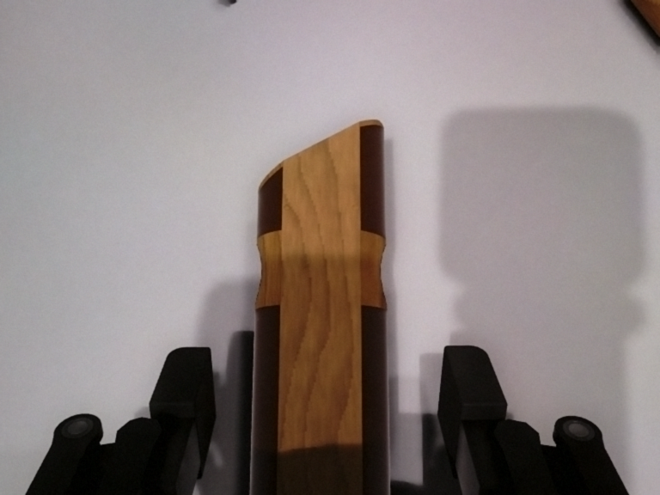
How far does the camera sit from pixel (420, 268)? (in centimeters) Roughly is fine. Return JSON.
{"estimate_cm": 16}
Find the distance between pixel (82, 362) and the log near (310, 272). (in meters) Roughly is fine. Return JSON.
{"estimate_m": 0.07}
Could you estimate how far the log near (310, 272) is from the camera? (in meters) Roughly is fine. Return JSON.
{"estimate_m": 0.13}
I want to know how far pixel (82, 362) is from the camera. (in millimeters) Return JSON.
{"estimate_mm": 158}
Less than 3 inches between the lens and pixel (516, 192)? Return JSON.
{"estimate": false}
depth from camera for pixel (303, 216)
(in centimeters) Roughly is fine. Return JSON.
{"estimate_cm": 13}
